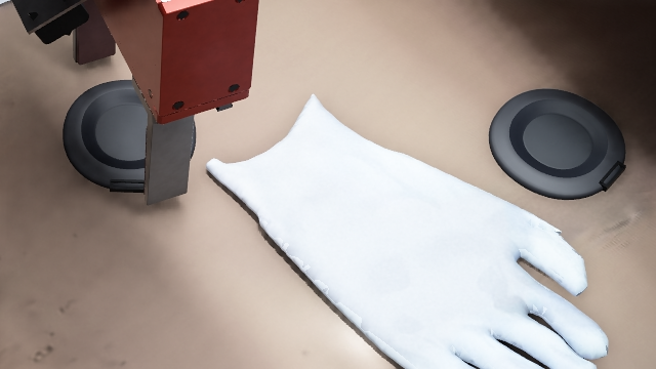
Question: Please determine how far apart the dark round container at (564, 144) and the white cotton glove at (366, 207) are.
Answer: 11 centimeters

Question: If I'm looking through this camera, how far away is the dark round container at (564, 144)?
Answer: 114 centimeters

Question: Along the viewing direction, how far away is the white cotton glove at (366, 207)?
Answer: 110 centimeters

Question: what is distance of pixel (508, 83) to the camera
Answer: 116 centimeters

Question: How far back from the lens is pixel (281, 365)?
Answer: 105 centimeters

